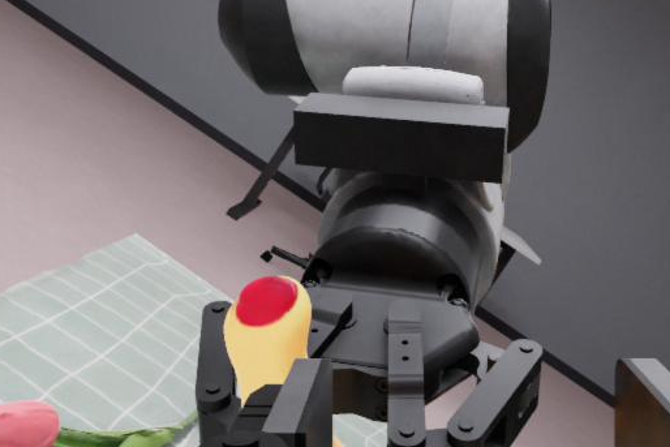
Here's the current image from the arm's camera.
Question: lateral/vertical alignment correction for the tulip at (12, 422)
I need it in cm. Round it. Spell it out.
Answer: Twenty-three centimetres left and twelve centimetres down.

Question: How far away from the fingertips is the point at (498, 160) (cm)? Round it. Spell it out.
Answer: Eighteen centimetres.

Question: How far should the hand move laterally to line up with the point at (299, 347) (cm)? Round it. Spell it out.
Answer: Four centimetres left.

